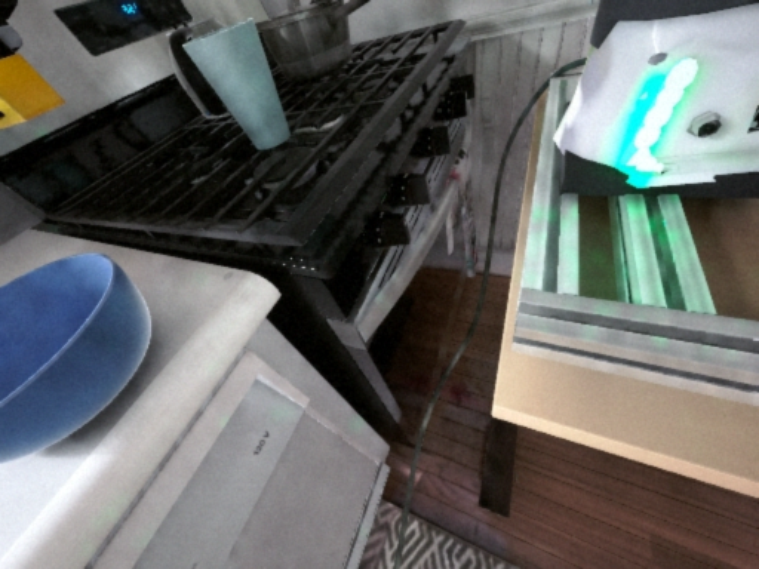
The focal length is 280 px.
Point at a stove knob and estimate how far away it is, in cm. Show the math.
Location: (414, 188)
Edge pixels: (394, 190), (429, 190)
Size in the image = 429 - 394 = 35 px
True size ≈ 5.3 cm
Depth = focal length × true size / size in the image = 280 × 5.3 / 35 = 42.4 cm
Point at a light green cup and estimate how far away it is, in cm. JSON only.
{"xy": [234, 51], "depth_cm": 32.2}
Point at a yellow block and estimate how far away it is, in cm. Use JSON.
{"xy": [15, 85], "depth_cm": 17.2}
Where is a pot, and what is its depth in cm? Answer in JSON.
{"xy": [309, 43], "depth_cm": 56.1}
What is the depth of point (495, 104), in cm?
83.2
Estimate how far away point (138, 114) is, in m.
0.586
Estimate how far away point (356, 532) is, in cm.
70.3
